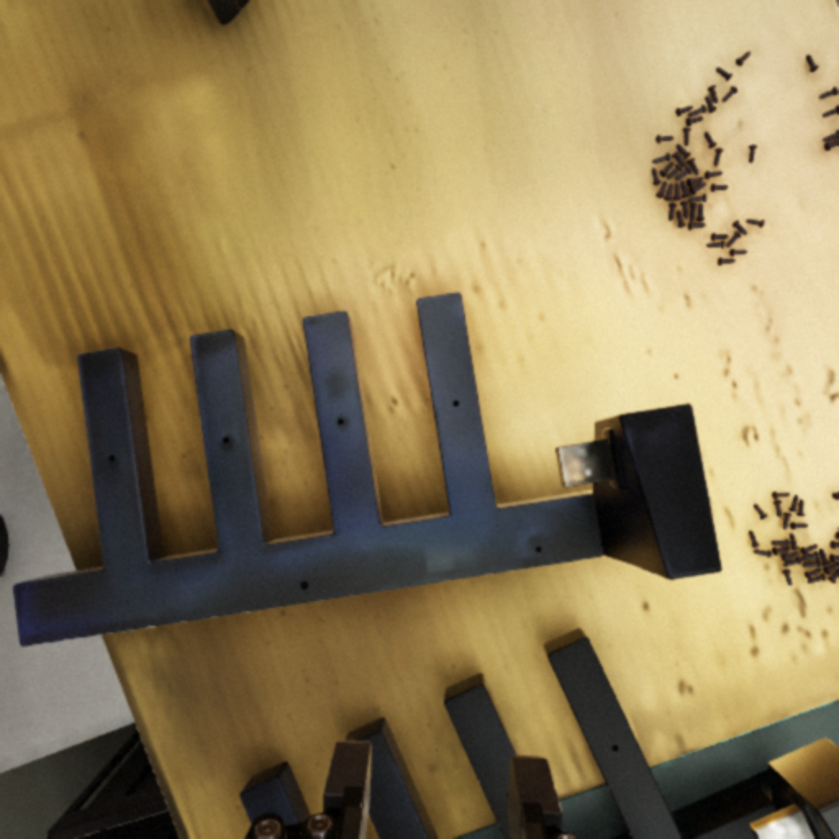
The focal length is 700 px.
Input: I need to point straight at the spot at column 713, row 254. How much left/right, how much up/down?
Output: right 10.2 cm, up 12.2 cm
Input: Along the approach axis only, how far from the fingertips to the spot at column 767, row 453?
Output: 10.9 cm
Input: How far must the fingertips go to be at the black rack at column 644, row 469?
Output: 9.4 cm
Input: Do the fingers need to come up or go down in the wrist cam's view to aim at the spot at column 767, row 453?
Output: up
Input: Does the TCP fall short of the spot at column 713, row 254 after 30 cm along its heading? True or false?
Output: false
Input: How far are you from the spot at column 556, row 736? Measure from the fingertips.
Output: 11.5 cm
Input: Lateral shift needed to align the end effector with the spot at column 767, row 453?
Output: right 12.3 cm
